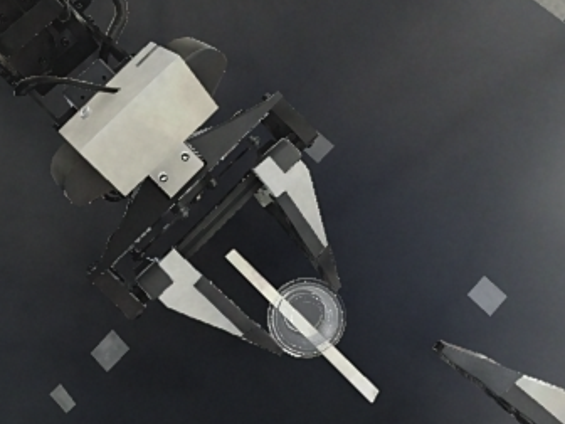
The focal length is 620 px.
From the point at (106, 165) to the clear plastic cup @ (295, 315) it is 5.7 inches.
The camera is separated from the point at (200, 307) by 13.5 inches.
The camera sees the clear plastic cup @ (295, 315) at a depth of 13.8 inches.
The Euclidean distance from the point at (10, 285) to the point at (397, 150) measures 12.3 inches.
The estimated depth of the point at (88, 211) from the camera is 19.0 inches.
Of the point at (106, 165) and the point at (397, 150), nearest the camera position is the point at (106, 165).
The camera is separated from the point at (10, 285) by 18.5 inches.
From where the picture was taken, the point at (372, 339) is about 17.7 inches away.
